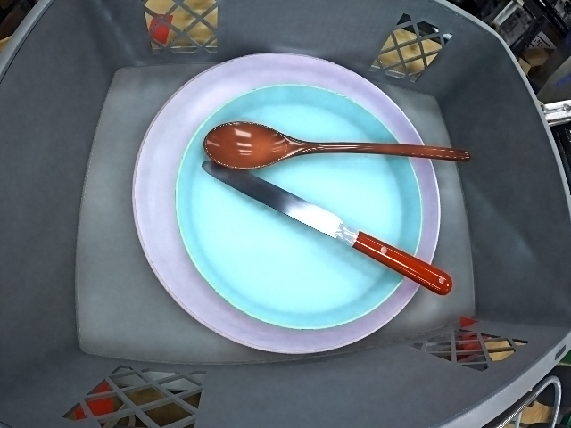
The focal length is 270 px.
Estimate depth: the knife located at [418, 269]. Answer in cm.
About 16.9 centimeters.

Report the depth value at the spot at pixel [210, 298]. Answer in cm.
About 17.0 centimeters.

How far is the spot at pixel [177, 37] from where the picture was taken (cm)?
About 18.2 centimeters.

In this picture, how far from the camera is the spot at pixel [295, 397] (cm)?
About 11.4 centimeters.

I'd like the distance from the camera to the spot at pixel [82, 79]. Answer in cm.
About 14.6 centimeters.

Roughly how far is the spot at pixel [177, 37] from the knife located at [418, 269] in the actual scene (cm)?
About 26.7 centimeters.

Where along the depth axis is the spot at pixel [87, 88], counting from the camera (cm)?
About 15.7 centimeters.

